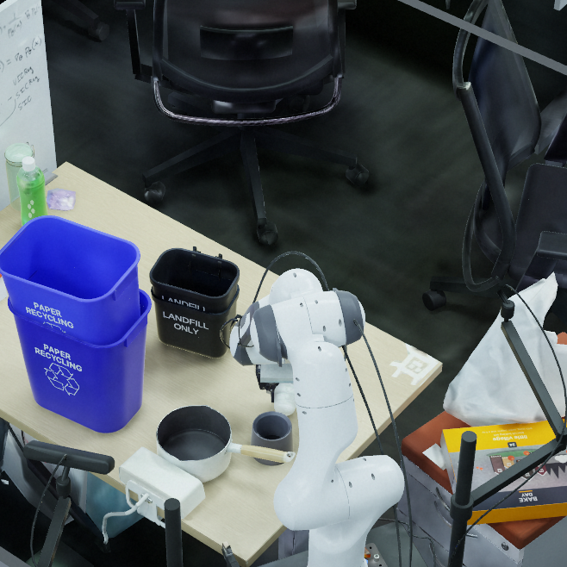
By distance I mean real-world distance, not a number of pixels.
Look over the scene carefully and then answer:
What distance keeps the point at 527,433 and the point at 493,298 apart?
1.238m

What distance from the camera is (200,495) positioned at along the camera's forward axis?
4234 mm

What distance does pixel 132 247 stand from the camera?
4.188 meters

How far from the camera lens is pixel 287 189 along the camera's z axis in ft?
20.138

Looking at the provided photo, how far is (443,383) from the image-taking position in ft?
18.198

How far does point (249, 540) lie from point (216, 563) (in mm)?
916

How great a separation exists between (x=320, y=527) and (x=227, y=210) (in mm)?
2332

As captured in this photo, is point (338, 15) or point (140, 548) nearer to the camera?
point (140, 548)

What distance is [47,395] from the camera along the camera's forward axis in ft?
14.412

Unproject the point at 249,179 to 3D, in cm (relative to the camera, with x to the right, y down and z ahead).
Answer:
(-10.3, -31.4, 598.8)

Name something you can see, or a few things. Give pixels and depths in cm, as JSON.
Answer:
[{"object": "blue recycling bin", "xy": [109, 318], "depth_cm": 413.8}, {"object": "white box", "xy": [132, 472], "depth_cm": 424.1}, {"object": "black waste bin", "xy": [183, 318], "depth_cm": 448.9}, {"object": "white saucepan", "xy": [194, 426], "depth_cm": 439.7}]

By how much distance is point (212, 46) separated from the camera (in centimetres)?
568.8

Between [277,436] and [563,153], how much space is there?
162.9cm

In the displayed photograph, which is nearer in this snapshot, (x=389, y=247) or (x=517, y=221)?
(x=517, y=221)

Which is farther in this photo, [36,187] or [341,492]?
[36,187]

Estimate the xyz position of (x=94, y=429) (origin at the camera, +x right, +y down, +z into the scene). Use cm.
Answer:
(-41.9, 32.3, 439.0)

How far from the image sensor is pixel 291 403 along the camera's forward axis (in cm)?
439.1

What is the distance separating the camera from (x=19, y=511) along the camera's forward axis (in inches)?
204.60
